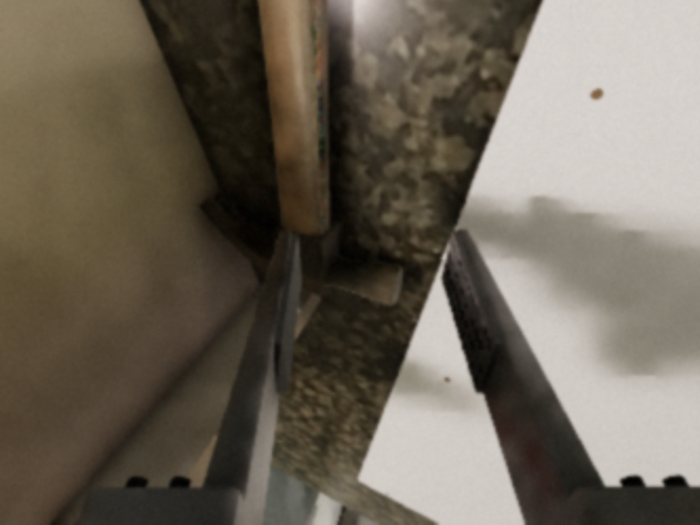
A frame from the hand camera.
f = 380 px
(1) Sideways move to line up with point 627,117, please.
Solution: Just about 3.8 inches to the right.
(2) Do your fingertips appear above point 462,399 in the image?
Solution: Yes.
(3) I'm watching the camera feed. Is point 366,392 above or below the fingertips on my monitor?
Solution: In the picture, point 366,392 is below the fingertips.
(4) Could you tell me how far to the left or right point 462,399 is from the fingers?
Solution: It's 2.8 inches to the right.
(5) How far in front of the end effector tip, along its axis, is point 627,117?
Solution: About 1.1 inches along the axis.
